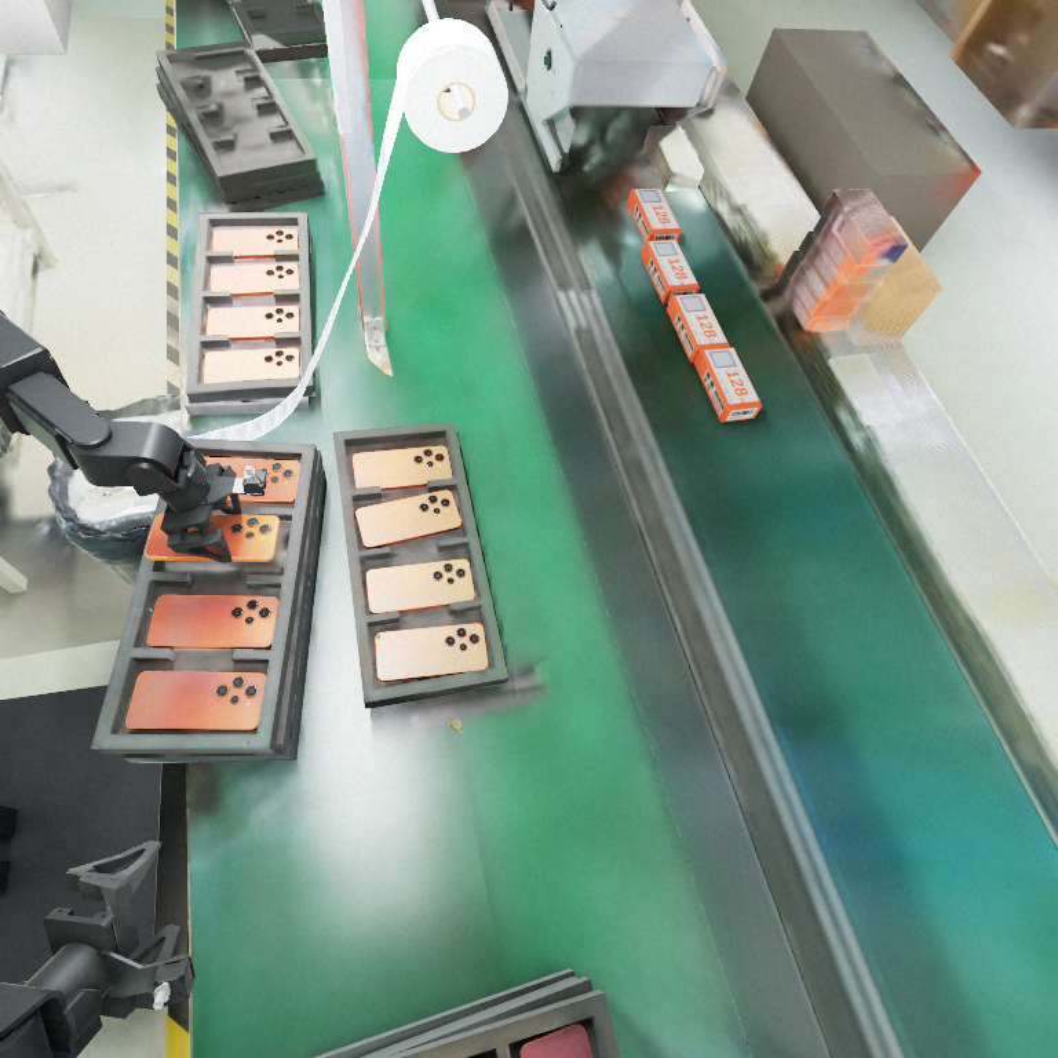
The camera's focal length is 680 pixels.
- How wide is the carton near (x=704, y=328) where the fingers would close on it? Tell me briefly.
- About 0.09 m, judging by the image.
- Nearer to camera: the dark grey tray near (x=149, y=577), or the tray near (x=274, y=201)? Tell me briefly.
- Looks like the dark grey tray.
